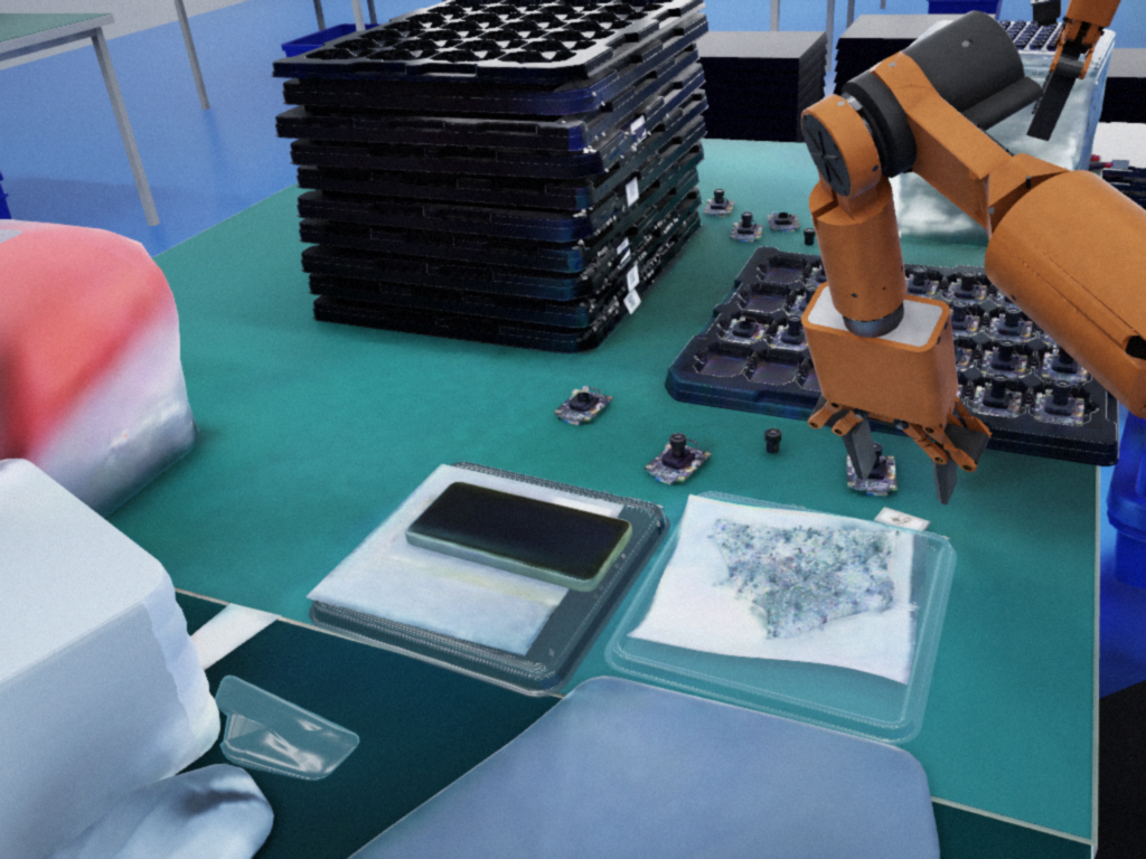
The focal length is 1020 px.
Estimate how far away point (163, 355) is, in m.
0.899
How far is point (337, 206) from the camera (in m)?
1.120
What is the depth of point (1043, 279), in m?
0.408
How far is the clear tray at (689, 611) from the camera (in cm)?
70.2
